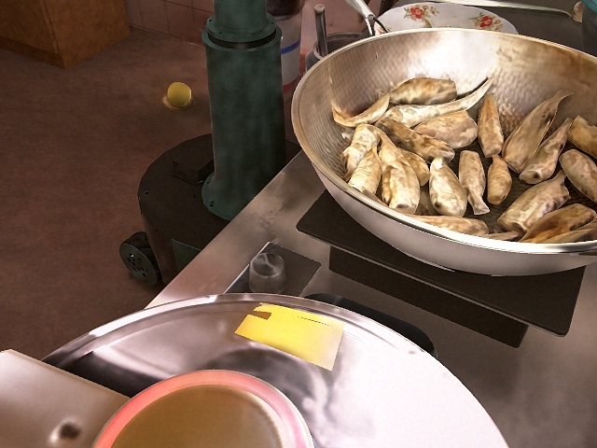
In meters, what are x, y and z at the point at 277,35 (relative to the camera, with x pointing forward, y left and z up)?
(1.102, 0.041, 0.373)

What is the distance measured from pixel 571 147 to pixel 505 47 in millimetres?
139

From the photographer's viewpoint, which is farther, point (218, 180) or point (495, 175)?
point (218, 180)

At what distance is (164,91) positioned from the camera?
2.250 m

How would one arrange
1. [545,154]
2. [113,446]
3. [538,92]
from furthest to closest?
[538,92], [545,154], [113,446]

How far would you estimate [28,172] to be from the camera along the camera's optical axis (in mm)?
1862

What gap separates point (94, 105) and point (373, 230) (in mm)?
1960

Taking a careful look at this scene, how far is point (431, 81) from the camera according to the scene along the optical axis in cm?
64.8

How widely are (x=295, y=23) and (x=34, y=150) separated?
1.023 meters

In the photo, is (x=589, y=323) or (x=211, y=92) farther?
(x=211, y=92)

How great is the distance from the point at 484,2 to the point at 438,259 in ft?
2.206

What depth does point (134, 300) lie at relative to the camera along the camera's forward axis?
57.76 inches

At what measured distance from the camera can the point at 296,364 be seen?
26.8 centimetres

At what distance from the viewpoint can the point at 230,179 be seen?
4.140ft

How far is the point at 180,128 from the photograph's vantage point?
2.055m

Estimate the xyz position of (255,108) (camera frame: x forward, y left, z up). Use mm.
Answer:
(1136, 88, 235)

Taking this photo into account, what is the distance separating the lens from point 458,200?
1.773 feet
